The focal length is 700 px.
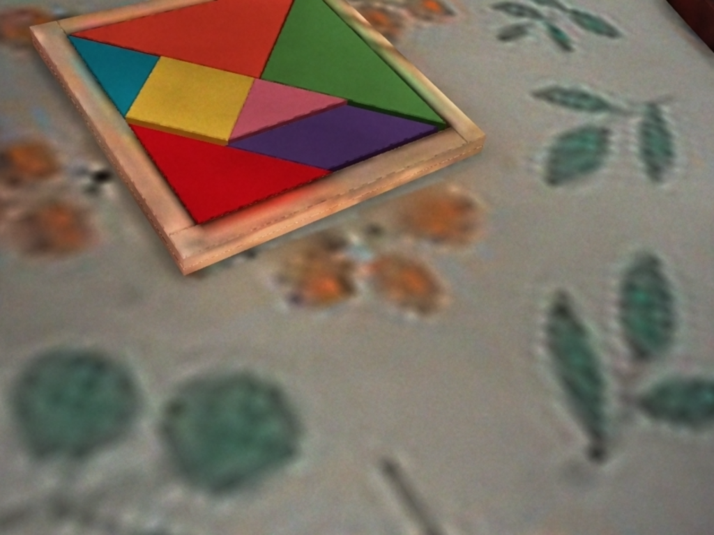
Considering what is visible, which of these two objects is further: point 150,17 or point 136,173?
point 150,17

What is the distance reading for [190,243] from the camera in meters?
0.200

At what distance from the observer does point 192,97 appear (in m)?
0.237

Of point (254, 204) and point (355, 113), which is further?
point (355, 113)

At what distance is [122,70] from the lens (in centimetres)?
24.0

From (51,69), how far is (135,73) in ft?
0.099

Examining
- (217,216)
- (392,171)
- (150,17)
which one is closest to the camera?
(217,216)

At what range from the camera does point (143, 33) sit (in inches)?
10.00

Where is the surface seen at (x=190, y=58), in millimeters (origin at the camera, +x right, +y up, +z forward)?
(-59, 75, 249)

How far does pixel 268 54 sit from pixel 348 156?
58 millimetres

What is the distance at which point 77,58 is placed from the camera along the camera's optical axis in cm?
24.0

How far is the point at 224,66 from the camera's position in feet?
0.819

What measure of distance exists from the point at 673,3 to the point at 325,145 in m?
0.215

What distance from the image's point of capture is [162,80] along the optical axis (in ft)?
0.787

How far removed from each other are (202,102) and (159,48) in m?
0.032

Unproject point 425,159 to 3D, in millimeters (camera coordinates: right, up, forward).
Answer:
(23, 36, 237)

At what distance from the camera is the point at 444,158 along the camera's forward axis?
0.243 metres
